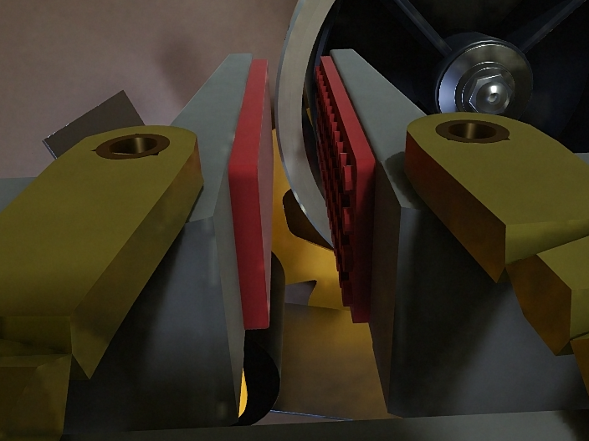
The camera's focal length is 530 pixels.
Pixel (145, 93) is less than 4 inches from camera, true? No.
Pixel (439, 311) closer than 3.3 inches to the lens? Yes.
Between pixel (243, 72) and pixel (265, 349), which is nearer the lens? Pixel (243, 72).
